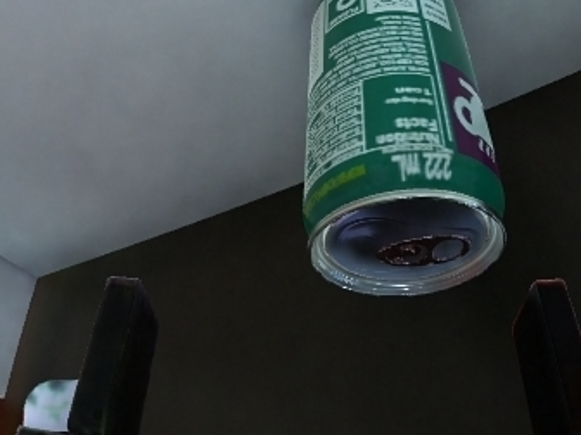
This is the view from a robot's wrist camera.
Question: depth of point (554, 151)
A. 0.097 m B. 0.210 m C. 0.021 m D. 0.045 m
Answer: B.

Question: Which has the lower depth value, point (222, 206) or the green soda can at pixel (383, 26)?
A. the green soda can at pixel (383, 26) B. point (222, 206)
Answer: A.

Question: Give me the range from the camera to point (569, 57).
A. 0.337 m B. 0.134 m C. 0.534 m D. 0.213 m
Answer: D.

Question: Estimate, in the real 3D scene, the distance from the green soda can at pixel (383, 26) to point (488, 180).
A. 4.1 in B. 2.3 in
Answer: B.

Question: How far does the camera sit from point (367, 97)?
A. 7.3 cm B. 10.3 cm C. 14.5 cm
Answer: C.

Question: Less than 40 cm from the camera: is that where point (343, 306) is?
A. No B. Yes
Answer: B.

